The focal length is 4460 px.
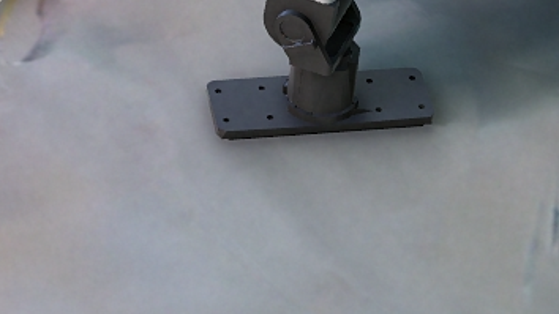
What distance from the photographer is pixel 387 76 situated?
4062 millimetres

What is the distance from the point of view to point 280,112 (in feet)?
13.164

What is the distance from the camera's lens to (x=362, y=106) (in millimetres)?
4028

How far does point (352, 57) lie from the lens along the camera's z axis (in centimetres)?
398.8

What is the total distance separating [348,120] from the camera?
4.012 meters
